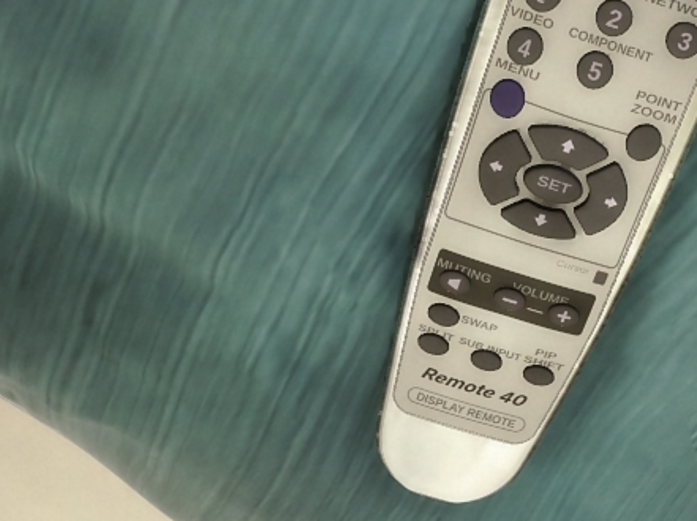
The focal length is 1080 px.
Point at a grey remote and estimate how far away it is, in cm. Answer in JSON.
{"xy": [547, 209], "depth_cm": 21.6}
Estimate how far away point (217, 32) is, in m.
0.214
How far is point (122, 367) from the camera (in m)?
0.265
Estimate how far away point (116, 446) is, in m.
0.295
